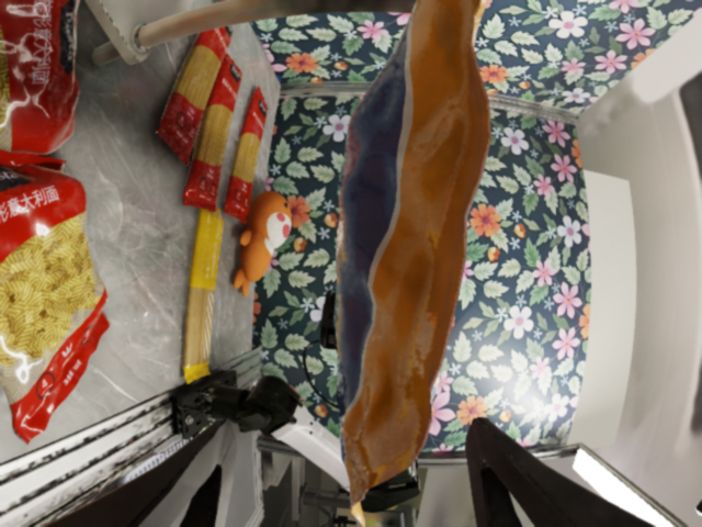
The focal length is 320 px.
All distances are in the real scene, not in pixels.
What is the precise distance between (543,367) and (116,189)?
3.221 feet

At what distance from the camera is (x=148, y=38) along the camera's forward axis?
0.195 metres

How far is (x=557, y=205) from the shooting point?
76.0 centimetres

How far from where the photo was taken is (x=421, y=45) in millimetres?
70

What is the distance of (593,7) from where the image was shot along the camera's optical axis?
346mm

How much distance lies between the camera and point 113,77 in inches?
9.47

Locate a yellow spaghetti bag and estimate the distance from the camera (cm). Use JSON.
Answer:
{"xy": [202, 351], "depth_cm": 47.5}

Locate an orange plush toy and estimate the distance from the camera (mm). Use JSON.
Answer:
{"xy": [268, 230], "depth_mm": 640}

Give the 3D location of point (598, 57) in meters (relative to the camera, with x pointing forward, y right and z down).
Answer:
(0.479, 0.586, -0.487)

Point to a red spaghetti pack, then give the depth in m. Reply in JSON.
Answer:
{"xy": [178, 113], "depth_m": 0.347}

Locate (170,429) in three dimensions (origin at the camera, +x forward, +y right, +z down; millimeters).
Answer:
(388, -276, 254)

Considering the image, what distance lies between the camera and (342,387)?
4.23 inches

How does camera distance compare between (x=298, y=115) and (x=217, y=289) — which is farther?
(x=298, y=115)

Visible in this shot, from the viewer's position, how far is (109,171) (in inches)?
10.67

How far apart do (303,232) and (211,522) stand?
30.73 inches

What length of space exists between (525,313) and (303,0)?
2.706 feet

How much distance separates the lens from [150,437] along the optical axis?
0.338m

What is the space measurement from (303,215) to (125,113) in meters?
0.569

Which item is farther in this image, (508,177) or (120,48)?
(508,177)

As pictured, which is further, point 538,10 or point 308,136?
point 308,136
